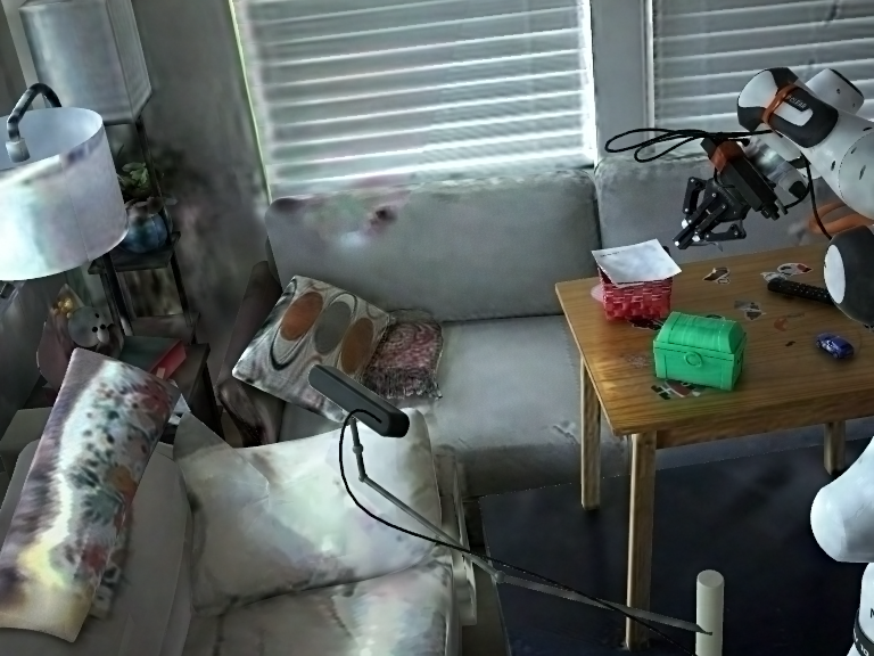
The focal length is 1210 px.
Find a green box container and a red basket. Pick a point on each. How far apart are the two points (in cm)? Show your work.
Green box container: pixel (675, 346), depth ~ 200.8 cm
Red basket: pixel (641, 302), depth ~ 219.8 cm
Offset in the image plane ~ 8.1 cm
Depth offset = 219.8 - 200.8 = 19.0 cm
Distance = sqrt(offset in the image plane**2 + depth offset**2) = sqrt(8.1**2 + 19.0**2) = 20.7 cm
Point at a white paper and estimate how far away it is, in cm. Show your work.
Pixel: (635, 264)
Edge pixels: (603, 270), (671, 257)
Size in pixels = sqrt((671 - 603)**2 + (270 - 257)**2) = 69 px
Actual size ~ 12.5 cm
Depth = focal length * actual size / size in pixels = 1210 * 12.5 / 69 = 219.2 cm
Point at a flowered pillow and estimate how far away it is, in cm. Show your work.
Pixel: (50, 538)
Edge pixels: (25, 480), (124, 517)
Size in pixels = sqrt((124 - 25)**2 + (517 - 480)**2) = 106 px
Actual size ~ 20.4 cm
Depth = focal length * actual size / size in pixels = 1210 * 20.4 / 106 = 232.9 cm
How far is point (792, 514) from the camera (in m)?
2.518
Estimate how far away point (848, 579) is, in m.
2.342
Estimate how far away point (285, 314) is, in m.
3.008
